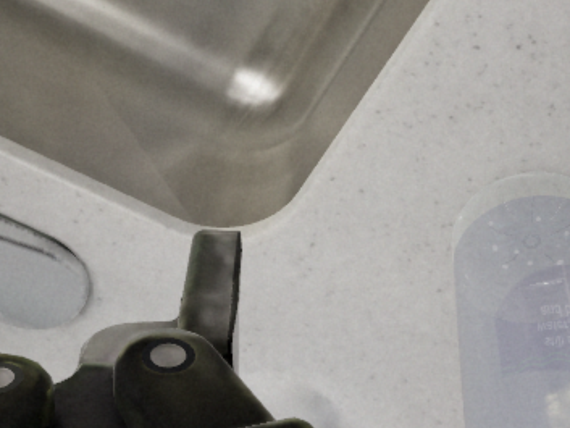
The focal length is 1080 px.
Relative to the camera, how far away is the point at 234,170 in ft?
1.947

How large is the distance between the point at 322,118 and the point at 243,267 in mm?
92

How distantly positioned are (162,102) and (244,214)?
0.317 feet

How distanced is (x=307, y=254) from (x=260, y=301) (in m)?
0.039

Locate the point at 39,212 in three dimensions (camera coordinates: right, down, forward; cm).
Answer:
(-11.7, -0.1, 51.8)

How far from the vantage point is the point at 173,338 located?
0.405ft

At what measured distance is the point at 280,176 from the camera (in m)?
0.574

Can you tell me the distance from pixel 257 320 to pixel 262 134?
0.122 m

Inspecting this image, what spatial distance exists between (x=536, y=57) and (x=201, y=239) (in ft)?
1.056

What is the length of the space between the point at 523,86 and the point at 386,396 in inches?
7.70

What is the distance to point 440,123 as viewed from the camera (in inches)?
18.57

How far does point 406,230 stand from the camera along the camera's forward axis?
1.664 feet

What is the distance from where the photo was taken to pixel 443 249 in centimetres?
51.2

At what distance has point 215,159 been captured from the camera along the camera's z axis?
59.9 centimetres

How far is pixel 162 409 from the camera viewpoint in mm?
111

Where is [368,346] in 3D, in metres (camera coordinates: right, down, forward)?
(0.043, 0.068, 0.553)

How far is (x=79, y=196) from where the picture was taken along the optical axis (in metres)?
0.510

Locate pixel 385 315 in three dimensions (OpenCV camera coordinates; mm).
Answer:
(50, 51, 540)
